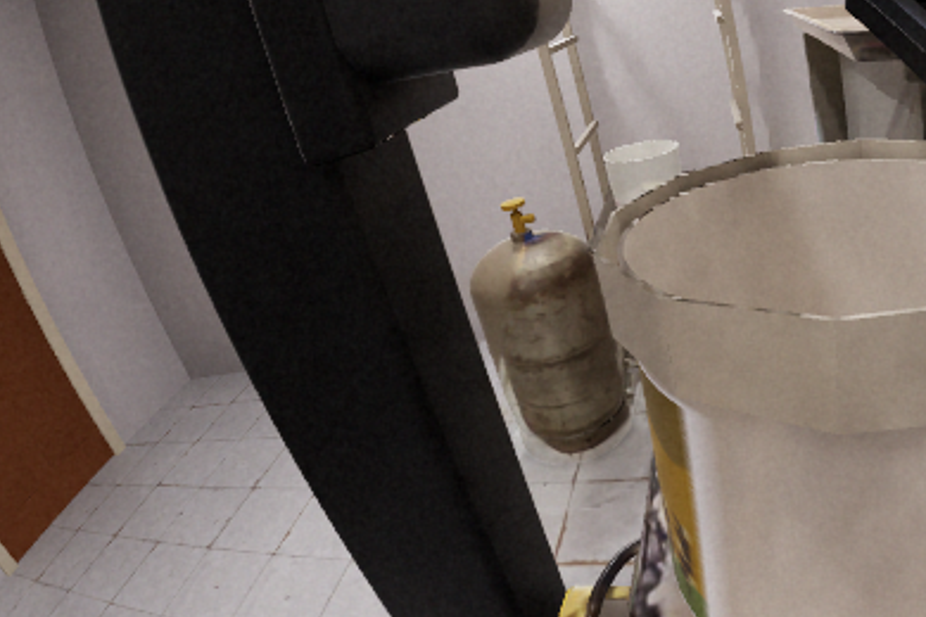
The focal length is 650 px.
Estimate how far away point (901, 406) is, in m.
0.12
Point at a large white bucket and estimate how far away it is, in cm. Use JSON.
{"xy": [912, 456], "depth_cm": 12.9}
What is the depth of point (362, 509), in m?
0.63
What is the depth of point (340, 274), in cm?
47.9
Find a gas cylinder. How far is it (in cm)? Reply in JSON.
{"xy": [578, 350], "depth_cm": 173.6}
